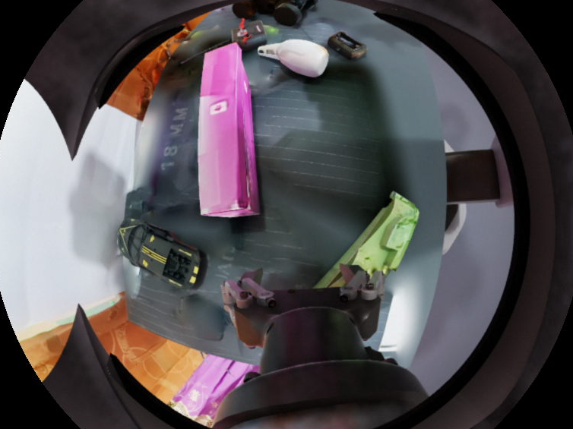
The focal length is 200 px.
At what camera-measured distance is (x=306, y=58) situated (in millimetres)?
280

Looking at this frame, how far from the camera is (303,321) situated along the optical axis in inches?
3.01

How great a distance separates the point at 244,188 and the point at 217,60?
19.9 cm

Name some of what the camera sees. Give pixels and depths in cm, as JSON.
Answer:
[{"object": "dark hollow casing", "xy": [350, 46], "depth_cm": 32.0}, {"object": "pink cardboard box", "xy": [224, 156], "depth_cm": 21.2}]

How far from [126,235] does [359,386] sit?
0.422 m

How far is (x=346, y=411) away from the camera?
2.6 centimetres

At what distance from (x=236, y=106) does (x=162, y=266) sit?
0.857 ft

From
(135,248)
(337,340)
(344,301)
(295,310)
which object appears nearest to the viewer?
(337,340)

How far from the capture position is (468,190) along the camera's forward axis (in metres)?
0.356

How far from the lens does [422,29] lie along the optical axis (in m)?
0.008

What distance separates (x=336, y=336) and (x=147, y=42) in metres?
0.085

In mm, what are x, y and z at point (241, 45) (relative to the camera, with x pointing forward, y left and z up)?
(326, 97, 364)

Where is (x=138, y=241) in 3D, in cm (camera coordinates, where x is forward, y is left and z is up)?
(28.4, 25.2, -4.6)

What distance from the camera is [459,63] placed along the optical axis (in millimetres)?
8

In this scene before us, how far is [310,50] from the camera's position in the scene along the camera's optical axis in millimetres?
272

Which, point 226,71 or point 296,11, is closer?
point 226,71

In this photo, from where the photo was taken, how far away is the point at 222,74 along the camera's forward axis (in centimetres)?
21.9

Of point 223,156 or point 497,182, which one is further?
point 497,182
